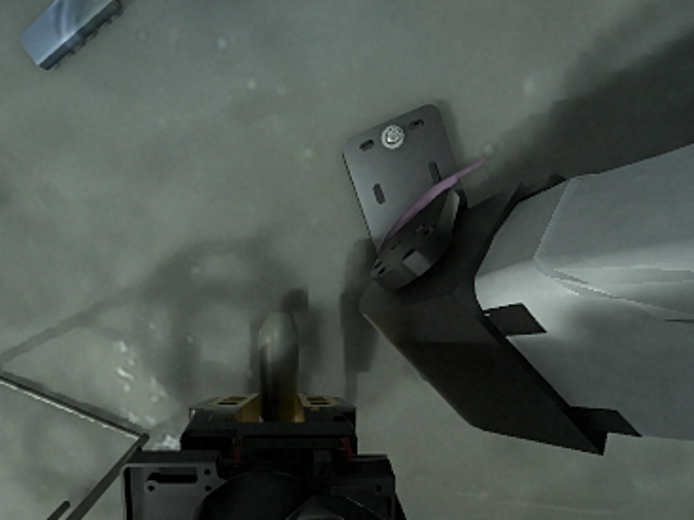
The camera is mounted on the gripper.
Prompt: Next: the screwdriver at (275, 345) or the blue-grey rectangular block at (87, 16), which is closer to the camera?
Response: Looks like the screwdriver.

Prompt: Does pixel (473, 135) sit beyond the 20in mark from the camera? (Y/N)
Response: N

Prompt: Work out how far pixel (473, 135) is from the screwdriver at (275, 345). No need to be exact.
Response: About 8in, straight-line.

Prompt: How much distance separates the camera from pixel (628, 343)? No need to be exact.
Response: 3in, roughly.

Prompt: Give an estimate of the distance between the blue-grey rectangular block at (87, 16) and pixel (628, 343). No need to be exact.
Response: Somewhere around 13in.

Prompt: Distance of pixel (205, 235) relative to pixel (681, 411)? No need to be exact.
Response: I'd say 10in.

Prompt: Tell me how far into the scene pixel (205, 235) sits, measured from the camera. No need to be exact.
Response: About 10in.

